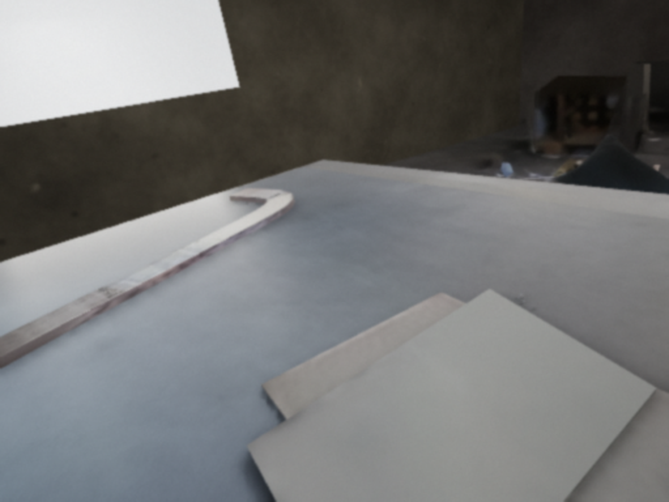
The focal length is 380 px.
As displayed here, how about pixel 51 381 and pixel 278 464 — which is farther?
pixel 51 381

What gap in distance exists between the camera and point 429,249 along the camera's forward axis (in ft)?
1.560

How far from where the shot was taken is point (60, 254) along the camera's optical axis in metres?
0.698

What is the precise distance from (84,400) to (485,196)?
585 millimetres

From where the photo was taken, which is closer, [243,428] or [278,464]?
[278,464]

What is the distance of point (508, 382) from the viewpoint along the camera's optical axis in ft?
0.841

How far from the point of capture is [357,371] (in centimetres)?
29.4

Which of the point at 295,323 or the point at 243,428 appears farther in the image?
the point at 295,323

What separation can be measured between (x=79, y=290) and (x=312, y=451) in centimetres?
46.5

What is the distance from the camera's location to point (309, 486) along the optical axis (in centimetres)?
21.3

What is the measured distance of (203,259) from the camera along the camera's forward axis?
0.564 metres

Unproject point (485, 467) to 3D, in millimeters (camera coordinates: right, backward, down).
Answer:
(83, -207, 119)

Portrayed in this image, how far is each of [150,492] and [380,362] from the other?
0.173 meters

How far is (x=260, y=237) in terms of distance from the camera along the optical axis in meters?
0.610

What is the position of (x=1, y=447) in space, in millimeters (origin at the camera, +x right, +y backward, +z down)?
(-254, -288, 150)

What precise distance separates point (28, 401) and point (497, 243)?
0.505m

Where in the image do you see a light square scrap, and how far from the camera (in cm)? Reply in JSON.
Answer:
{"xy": [286, 390], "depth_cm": 28.9}

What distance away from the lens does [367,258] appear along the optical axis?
48.0 centimetres
